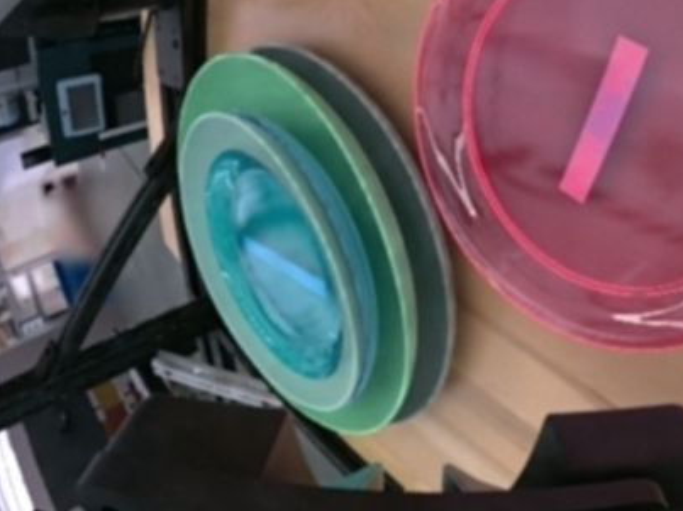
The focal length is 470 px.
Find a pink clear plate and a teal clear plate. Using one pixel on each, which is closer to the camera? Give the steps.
Pink clear plate: at (651, 173), depth ≈ 13.8 cm
Teal clear plate: at (292, 266), depth ≈ 28.1 cm
Comparison: 13.8 < 28.1
Answer: pink clear plate
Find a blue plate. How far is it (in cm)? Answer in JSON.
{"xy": [333, 197], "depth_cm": 21.5}
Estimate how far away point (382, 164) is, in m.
0.233
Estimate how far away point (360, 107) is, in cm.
22.5
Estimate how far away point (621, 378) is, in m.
0.181
